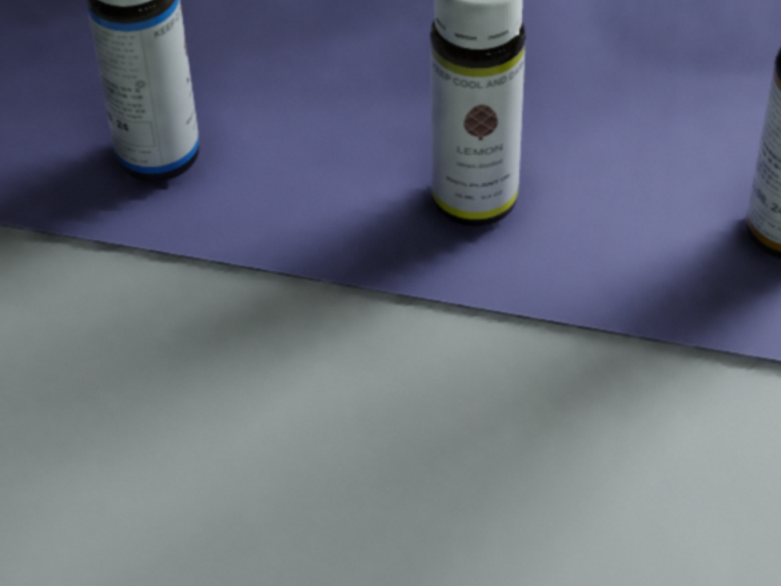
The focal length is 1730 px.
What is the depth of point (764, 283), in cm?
45.0
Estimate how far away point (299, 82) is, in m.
0.51
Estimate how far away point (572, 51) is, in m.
0.51
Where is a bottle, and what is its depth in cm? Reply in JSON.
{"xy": [151, 36], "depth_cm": 43.9}
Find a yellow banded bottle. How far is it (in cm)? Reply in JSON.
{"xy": [482, 154], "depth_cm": 44.3}
